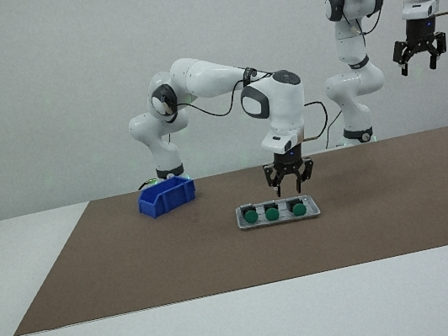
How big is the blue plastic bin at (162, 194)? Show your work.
True span ≈ 21.0 cm
Opposite edges: (138, 208), (194, 184)
Apparent span = √((194 − 138)² + (208 − 184)²) = 61 px
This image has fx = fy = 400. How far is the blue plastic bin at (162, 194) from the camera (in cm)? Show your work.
Distance = focal length × true span ÷ apparent span = 400 × 21.0 ÷ 61 = 137.7 cm
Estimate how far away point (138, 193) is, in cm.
161.2
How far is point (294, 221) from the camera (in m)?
1.13
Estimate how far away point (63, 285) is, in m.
1.04
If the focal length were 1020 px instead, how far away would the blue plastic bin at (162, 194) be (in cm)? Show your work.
Distance = focal length × true span ÷ apparent span = 1020 × 21.0 ÷ 61 = 351.1 cm
